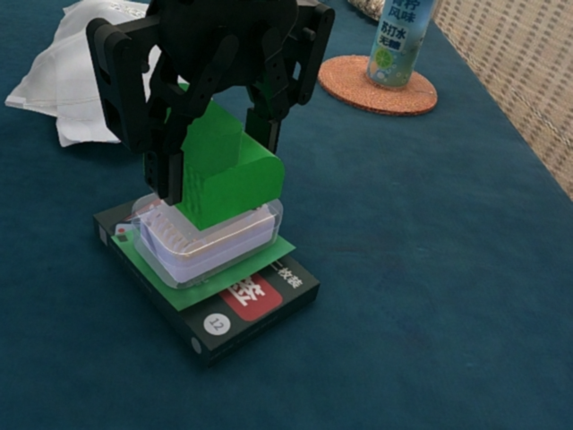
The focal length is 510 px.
### The blue drink can at (388, 55) is how far from point (373, 156)?
161 mm

### The green flat packet at (274, 253) is how far from the round woven coaster at (354, 92)?
331 mm

### Point (320, 147) is how far from point (329, 329)?
229 mm

### Point (371, 323) is how far from point (249, 65)?
193 mm

